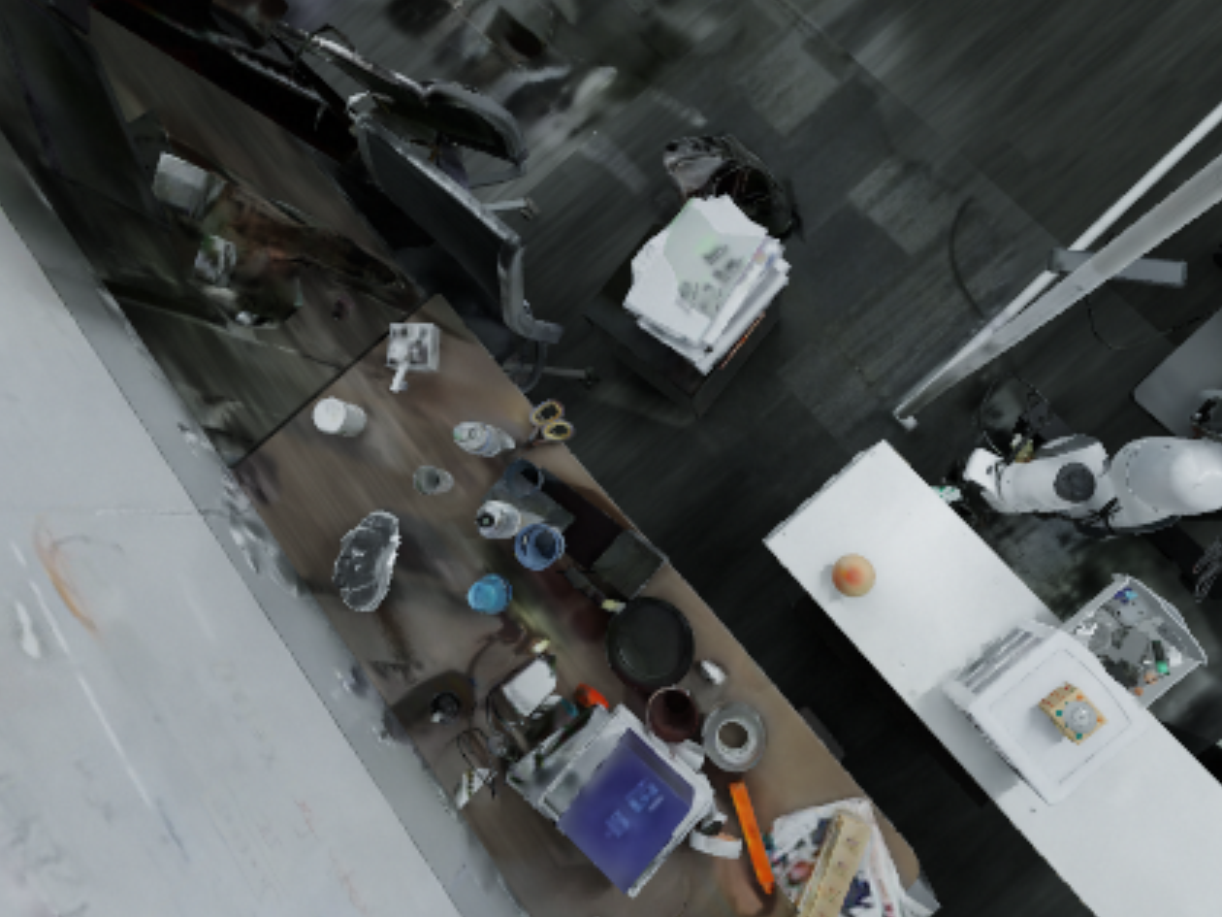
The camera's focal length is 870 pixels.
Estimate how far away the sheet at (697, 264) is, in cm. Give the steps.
Actual size: about 31.1 cm
Opposite edges: (659, 322), (736, 207)
Size in the image = sqrt((736 - 659)^2 + (322 - 207)^2) = 138 px
Depth = focal length * actual size / size in the image = 870 * 31.1 / 138 = 196.1 cm
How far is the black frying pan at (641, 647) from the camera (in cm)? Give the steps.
Actual size: about 14.1 cm
Opposite edges: (605, 635), (670, 602)
Size in the image = sqrt((670 - 605)^2 + (635 - 602)^2) = 73 px
Depth = focal length * actual size / size in the image = 870 * 14.1 / 73 = 168.0 cm
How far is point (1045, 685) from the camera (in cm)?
135.8
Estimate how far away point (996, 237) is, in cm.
249.4
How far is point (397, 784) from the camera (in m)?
1.630
